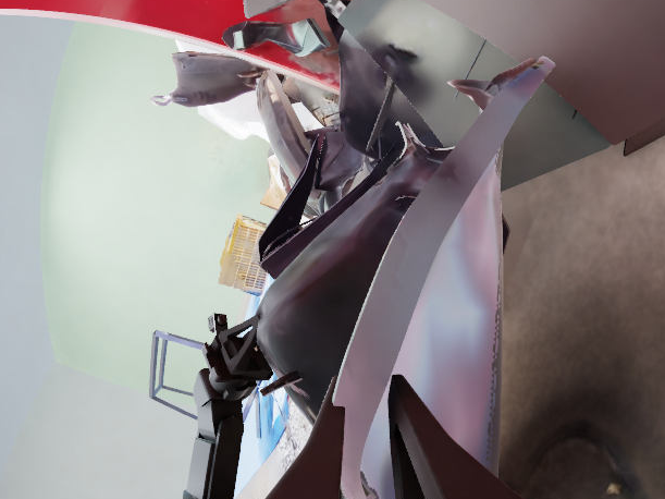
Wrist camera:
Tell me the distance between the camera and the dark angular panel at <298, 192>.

68.6 centimetres

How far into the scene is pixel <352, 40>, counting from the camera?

43.7 centimetres

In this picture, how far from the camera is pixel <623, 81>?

20.7 centimetres

